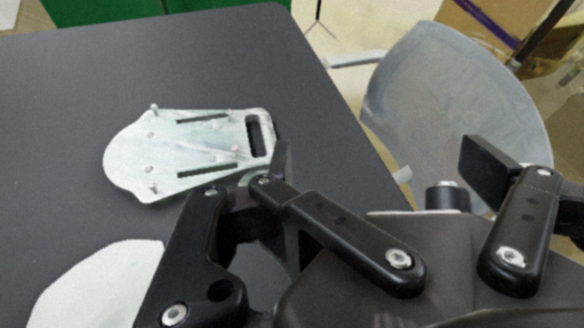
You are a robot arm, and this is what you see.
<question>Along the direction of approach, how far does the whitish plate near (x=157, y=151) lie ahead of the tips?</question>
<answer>30.0 cm</answer>
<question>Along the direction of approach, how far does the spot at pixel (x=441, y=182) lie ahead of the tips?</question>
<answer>7.6 cm</answer>
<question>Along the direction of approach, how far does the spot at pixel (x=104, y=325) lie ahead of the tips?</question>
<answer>7.0 cm</answer>
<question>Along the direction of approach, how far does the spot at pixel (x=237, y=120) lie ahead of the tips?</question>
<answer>37.2 cm</answer>
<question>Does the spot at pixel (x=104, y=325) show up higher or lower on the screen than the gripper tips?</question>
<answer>lower</answer>
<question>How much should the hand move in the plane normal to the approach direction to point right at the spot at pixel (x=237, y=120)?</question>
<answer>left 16.1 cm, down 12.0 cm</answer>
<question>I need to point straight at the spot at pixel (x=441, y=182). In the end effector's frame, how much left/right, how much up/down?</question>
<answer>right 8.3 cm, down 7.0 cm</answer>
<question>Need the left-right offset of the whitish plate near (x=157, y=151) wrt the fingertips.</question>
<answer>left 28.1 cm</answer>
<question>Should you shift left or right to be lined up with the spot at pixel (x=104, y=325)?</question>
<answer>left</answer>
